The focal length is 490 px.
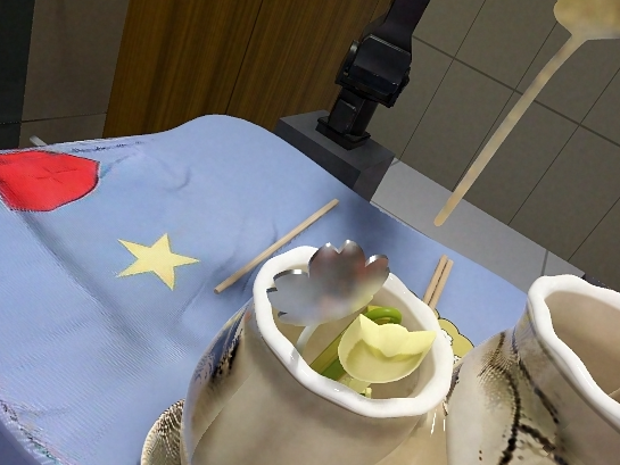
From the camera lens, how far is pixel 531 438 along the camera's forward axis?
5.65 inches

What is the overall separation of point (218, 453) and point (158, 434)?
0.245 ft

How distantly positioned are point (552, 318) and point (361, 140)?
546mm

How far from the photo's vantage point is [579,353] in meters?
0.197

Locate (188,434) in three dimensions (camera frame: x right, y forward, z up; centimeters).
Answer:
(-4.3, 17.6, -7.1)

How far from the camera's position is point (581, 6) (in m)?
0.135

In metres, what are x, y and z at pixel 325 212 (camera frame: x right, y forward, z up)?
(0.016, 0.486, 0.020)

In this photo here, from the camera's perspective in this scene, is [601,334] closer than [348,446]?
No

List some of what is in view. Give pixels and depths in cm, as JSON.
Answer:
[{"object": "gold fork", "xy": [587, 13], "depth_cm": 13.6}, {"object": "single wooden stick", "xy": [322, 213], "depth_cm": 47.9}, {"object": "silver flower-shaped spoon", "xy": [336, 291], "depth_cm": 10.6}]

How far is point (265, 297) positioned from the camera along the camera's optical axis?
159mm

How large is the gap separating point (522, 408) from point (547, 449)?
1.3 cm

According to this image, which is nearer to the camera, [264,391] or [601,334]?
[264,391]

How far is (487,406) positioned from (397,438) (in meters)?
0.030

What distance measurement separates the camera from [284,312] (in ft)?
0.359

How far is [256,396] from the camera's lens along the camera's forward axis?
0.155 m

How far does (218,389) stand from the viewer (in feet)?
0.543

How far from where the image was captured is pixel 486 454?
0.151 m

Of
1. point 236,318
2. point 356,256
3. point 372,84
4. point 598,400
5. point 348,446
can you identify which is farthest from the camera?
point 372,84
